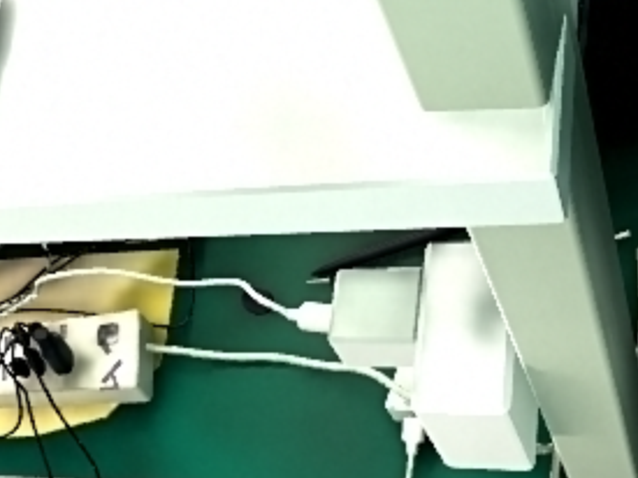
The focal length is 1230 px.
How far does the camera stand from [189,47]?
1.328ft

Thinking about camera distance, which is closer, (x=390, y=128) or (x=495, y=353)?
(x=390, y=128)

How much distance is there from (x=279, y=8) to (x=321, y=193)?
72 millimetres

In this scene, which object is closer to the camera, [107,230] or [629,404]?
[107,230]

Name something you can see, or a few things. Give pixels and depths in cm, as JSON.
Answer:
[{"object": "white charger block", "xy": [400, 409], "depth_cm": 74.4}, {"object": "black pen", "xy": [402, 247], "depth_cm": 81.4}]

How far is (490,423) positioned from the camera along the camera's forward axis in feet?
1.753

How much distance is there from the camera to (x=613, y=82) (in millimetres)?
838

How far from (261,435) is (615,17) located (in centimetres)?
36.7

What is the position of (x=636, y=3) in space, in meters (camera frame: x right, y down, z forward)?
(0.209, -0.156, 0.863)

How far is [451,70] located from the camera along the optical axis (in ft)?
1.131

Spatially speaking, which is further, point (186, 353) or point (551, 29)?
point (186, 353)

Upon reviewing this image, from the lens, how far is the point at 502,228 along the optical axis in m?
0.425

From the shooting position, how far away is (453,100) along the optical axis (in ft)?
1.175

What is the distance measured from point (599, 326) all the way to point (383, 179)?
16.6cm

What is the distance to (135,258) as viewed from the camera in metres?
0.878

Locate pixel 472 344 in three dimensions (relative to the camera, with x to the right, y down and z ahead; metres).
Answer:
(0.065, 0.046, 0.538)

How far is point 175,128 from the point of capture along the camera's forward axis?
39.0 centimetres

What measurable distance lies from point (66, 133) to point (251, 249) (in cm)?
45.7
